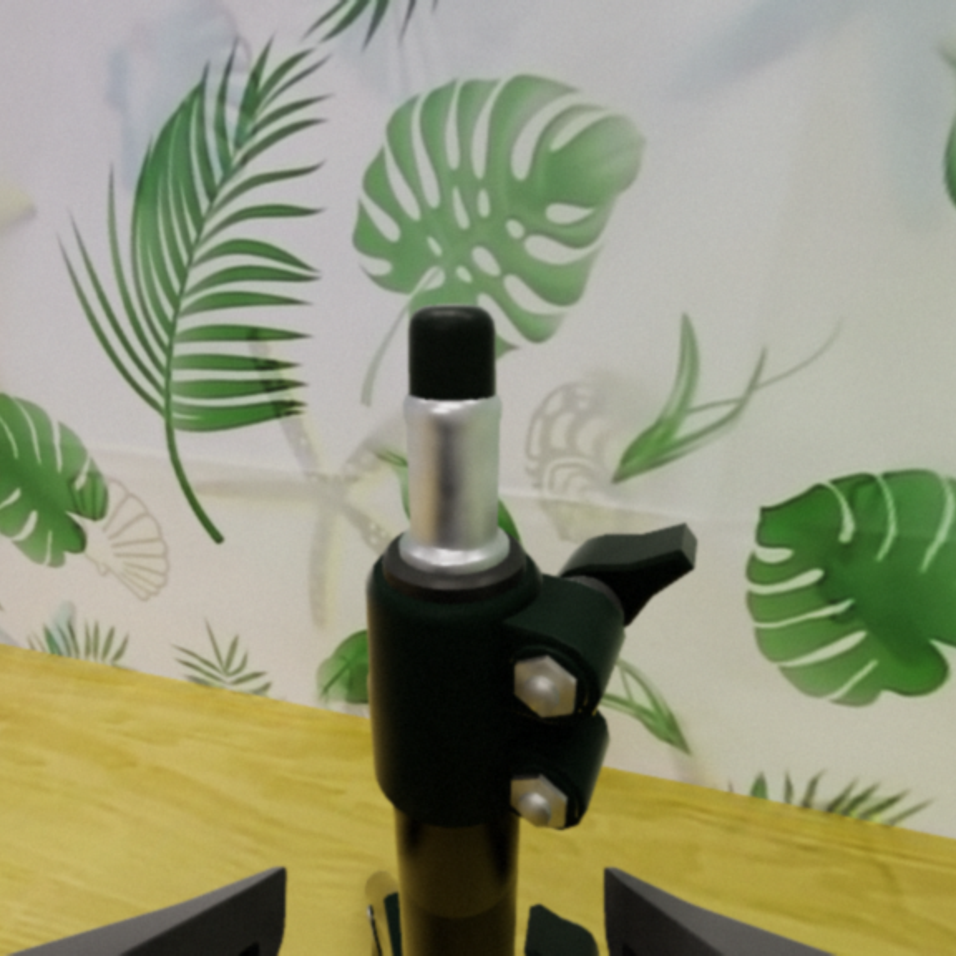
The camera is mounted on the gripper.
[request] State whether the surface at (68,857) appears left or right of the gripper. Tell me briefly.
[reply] left
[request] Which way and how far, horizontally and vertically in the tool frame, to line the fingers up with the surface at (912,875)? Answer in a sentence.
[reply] Go 26.7 cm right and 12.4 cm down.
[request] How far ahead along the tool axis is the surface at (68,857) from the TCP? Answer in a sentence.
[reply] That'd be 22.8 cm.
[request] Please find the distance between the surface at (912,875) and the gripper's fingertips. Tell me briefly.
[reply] 36.5 cm in a straight line.
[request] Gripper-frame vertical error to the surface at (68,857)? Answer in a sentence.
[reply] You'd move 12.1 cm down.
